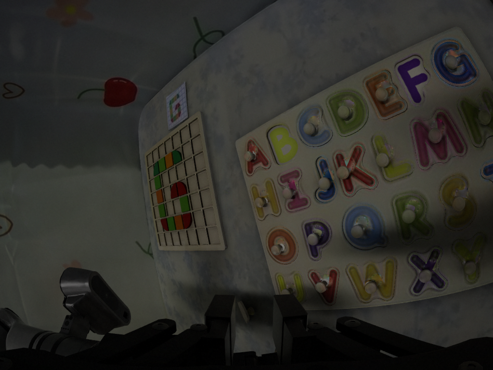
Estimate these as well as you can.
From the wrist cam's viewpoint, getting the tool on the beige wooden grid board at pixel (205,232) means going up.
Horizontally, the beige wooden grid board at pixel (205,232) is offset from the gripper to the left.
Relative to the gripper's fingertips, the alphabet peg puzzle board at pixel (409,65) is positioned 15 centimetres right, 17 centimetres up and 6 centimetres forward.
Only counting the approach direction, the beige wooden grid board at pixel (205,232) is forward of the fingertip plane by 30 centimetres.
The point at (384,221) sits 19 centimetres from the camera.
